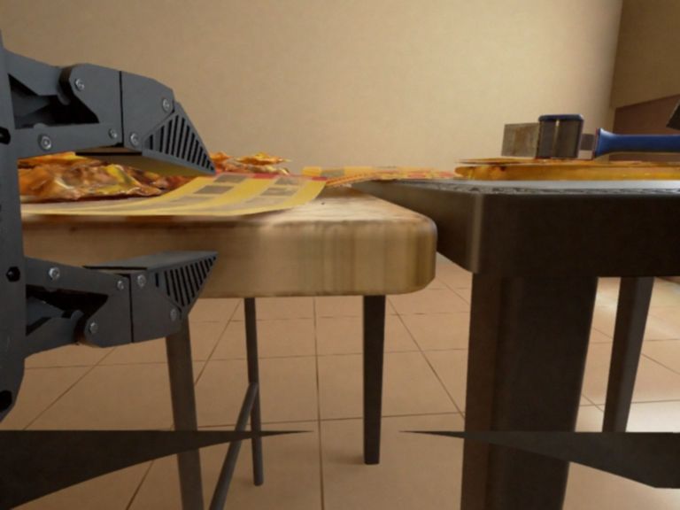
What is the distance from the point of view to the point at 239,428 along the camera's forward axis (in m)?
0.76

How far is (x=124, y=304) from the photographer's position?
127 mm

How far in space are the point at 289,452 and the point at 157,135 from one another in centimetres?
112.9

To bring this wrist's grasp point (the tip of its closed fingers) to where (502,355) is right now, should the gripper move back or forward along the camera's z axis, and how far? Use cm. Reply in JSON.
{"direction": "forward", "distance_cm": 3.6}

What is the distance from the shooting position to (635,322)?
100.5cm

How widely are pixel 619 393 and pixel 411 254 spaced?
1143 mm

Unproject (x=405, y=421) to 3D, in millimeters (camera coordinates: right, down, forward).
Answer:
(204, 524, 1227)

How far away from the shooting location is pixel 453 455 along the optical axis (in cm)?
107.8

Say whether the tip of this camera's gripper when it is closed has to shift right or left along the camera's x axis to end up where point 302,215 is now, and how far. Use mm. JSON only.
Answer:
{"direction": "right", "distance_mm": 52}

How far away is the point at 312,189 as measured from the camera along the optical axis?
1.454 ft

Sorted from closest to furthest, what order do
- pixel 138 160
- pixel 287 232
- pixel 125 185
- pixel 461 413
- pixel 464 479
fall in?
1. pixel 138 160
2. pixel 287 232
3. pixel 464 479
4. pixel 125 185
5. pixel 461 413

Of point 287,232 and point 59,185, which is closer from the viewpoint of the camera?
point 287,232

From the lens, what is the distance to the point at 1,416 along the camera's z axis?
2.69 inches

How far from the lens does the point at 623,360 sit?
1.03 meters

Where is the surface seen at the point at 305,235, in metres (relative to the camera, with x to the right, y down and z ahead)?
(-0.020, -0.011, 0.225)

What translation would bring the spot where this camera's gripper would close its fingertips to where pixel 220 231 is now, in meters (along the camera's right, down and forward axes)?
(0.009, 0.008, 0.019)

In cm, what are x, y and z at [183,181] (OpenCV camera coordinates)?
(-19.6, -9.2, 49.0)

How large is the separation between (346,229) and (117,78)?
134 mm

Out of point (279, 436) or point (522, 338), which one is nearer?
point (522, 338)

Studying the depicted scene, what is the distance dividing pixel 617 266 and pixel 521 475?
0.15 meters

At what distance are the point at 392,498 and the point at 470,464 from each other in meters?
0.78

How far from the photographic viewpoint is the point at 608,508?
0.90 m

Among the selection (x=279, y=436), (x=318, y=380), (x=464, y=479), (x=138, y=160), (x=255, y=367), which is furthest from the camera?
(x=318, y=380)

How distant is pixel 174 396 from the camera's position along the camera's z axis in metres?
0.44

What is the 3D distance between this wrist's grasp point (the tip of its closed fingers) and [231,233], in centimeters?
2.6

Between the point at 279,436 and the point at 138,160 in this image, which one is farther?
the point at 279,436

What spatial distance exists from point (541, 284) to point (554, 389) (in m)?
0.07
